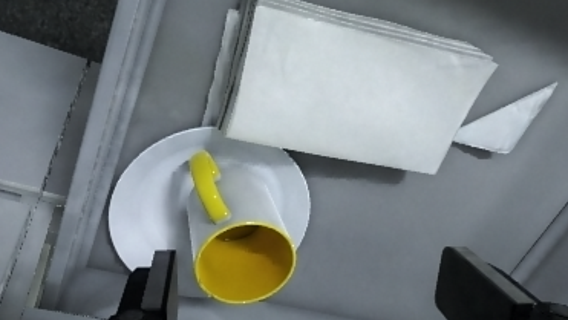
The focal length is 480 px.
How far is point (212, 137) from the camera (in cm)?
41.9
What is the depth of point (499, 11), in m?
0.411
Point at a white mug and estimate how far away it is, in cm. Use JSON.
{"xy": [251, 265], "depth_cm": 43.9}
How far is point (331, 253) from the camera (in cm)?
52.1
